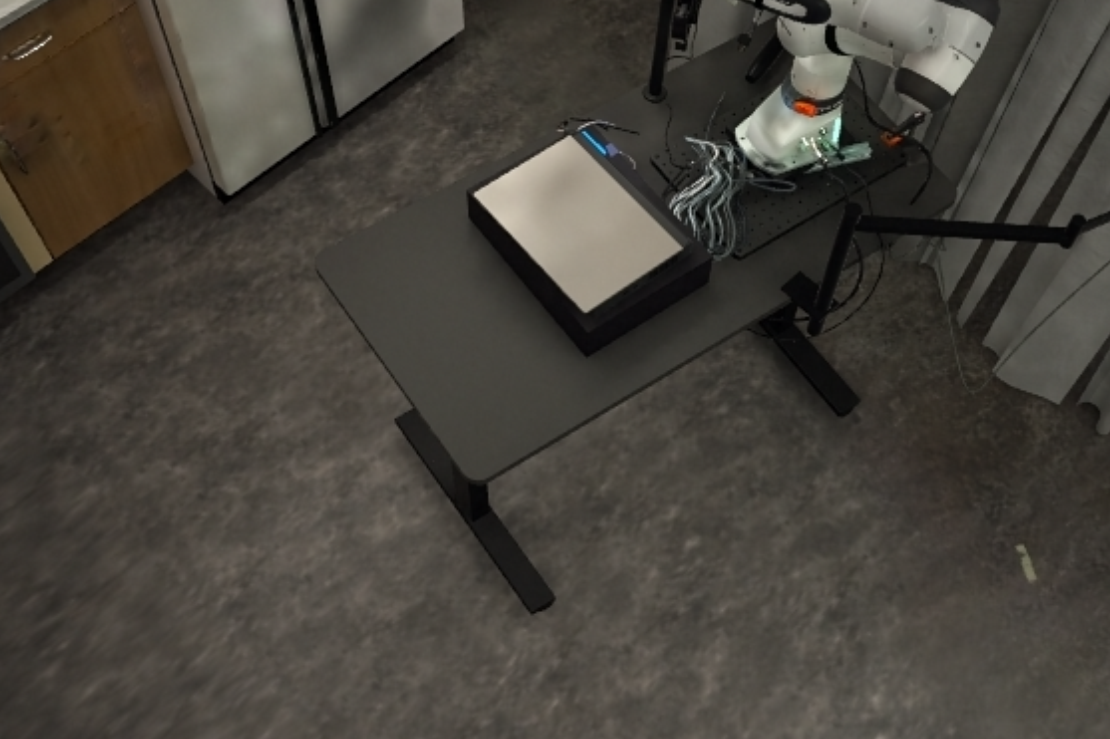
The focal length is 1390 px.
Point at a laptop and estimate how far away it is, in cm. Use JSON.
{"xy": [590, 200], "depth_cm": 265.9}
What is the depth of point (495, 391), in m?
2.620
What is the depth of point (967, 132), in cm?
334.1
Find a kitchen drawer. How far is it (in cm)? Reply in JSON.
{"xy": [52, 14], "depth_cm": 305.8}
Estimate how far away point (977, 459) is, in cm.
357.8
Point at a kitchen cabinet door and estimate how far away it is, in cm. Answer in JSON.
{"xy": [42, 124], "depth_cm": 325.7}
